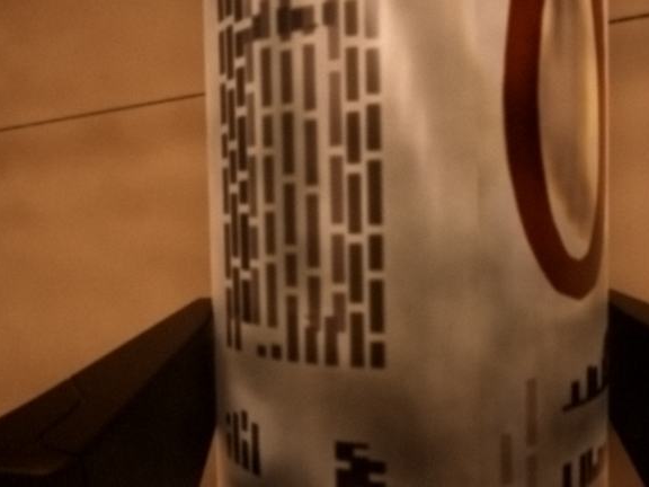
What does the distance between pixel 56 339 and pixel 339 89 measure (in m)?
0.132

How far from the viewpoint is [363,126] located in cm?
7.7

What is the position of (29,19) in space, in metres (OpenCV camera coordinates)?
(-0.080, -0.060, 0.173)

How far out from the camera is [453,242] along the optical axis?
0.076 m

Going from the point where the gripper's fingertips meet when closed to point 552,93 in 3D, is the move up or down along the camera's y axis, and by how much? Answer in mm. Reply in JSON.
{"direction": "up", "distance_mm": 33}

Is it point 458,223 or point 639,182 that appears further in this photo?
point 639,182

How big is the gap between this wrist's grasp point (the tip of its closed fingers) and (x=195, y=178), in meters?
0.072

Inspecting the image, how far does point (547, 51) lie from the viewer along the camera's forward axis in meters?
0.079

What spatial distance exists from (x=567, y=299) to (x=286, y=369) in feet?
0.124

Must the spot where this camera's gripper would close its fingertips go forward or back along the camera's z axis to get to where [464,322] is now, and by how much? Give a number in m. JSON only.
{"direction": "back", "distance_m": 0.034}

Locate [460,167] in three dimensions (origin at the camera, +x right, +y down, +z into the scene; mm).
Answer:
(16, -9, 76)

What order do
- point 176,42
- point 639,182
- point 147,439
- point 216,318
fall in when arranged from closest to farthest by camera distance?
point 147,439, point 216,318, point 639,182, point 176,42

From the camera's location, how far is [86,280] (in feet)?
0.563

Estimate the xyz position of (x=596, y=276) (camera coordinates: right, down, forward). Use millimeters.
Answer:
(38, 5, 87)

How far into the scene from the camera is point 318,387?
3.17 inches

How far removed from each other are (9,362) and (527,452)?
0.154 metres

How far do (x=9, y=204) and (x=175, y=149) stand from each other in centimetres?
5.5

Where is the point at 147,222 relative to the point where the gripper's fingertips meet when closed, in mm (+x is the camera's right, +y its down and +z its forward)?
(-58, -19, 54)

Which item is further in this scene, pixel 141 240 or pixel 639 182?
pixel 141 240

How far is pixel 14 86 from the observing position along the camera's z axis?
176 millimetres

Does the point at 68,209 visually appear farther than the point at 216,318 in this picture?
Yes

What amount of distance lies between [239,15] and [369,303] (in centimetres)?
4.3

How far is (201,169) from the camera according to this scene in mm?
159

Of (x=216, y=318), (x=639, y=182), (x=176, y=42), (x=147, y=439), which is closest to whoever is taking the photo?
(x=147, y=439)

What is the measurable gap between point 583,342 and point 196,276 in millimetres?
102

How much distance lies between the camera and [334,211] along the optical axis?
7.8 cm

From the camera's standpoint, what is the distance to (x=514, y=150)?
77 mm
